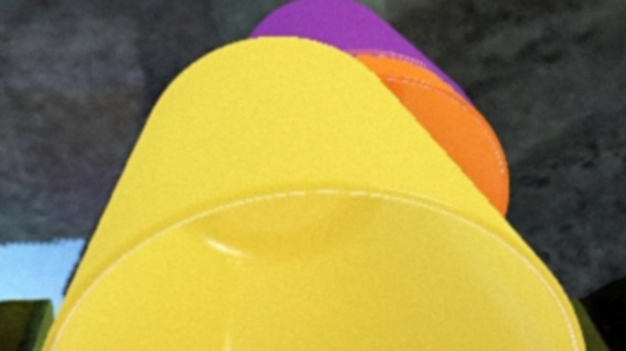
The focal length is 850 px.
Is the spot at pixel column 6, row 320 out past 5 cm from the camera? yes
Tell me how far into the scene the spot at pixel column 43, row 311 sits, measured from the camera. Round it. 11 cm
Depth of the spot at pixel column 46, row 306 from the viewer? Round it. 11 cm
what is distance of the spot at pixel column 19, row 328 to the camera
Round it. 11 cm
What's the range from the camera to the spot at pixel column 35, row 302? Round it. 11 cm
